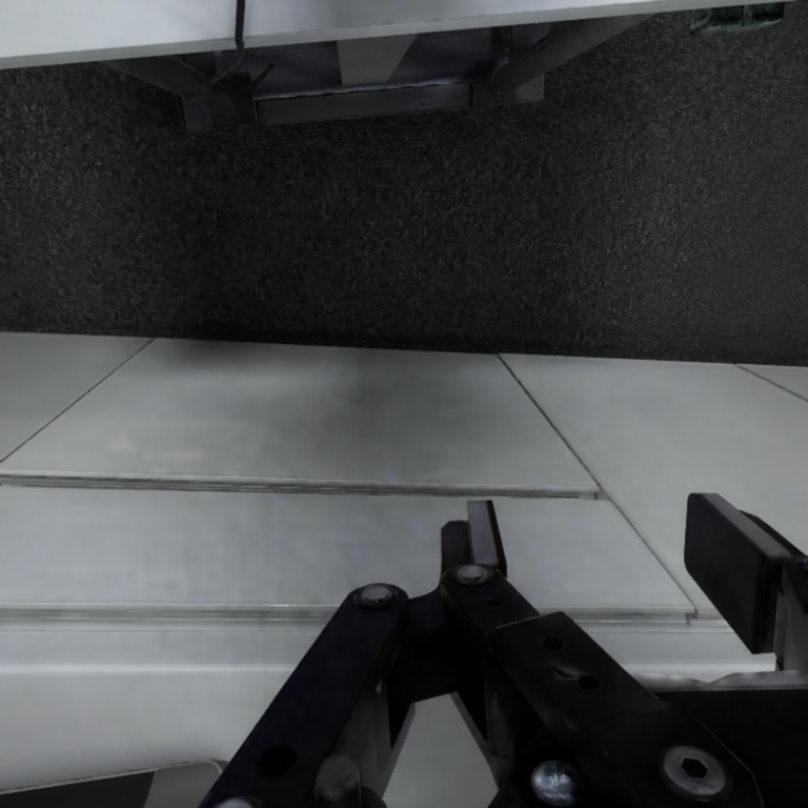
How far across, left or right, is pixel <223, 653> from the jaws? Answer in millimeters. 167 mm left
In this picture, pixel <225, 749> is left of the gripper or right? left
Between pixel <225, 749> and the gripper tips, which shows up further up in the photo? the gripper tips
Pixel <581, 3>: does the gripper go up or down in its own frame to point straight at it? up
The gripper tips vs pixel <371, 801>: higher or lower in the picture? higher
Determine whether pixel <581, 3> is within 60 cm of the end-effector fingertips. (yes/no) yes
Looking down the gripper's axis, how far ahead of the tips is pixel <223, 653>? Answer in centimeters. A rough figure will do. 17 cm
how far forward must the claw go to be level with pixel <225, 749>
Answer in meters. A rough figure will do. 0.16 m
